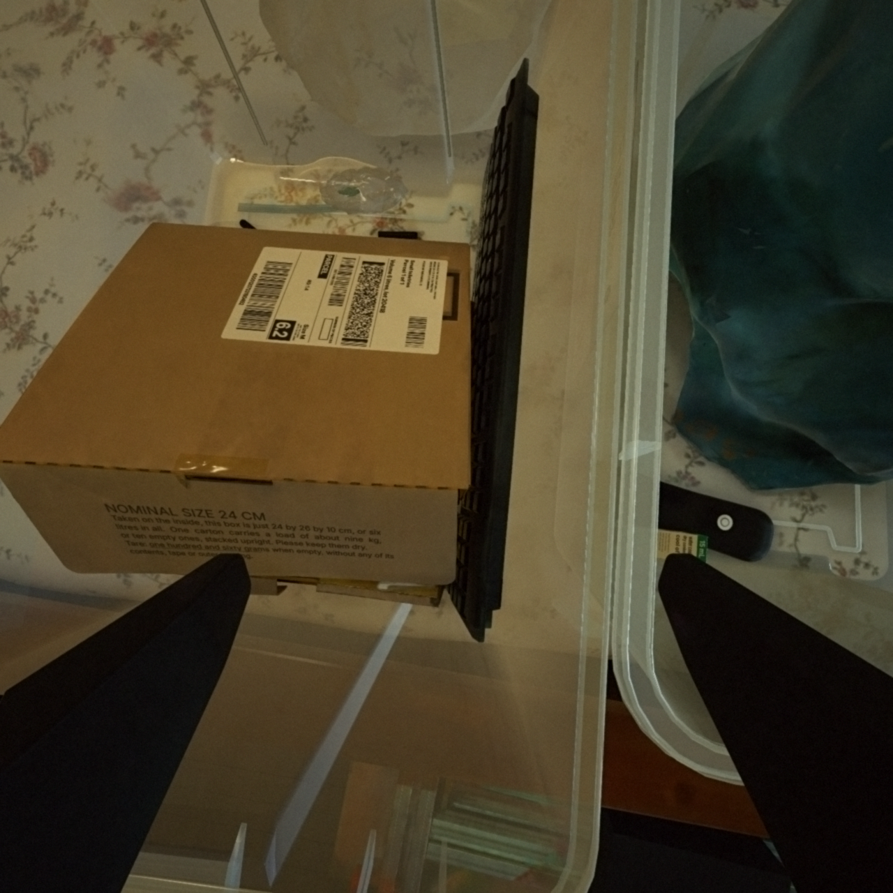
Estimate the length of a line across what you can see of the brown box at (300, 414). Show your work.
Real span ≈ 27.7 cm
Endpoints: (21, 396), (470, 426)
Span in the image = √((470 - 21)² + (426 - 396)²) = 450 px
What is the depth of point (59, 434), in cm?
23.3
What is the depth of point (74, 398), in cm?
24.4
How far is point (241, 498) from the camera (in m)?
0.237
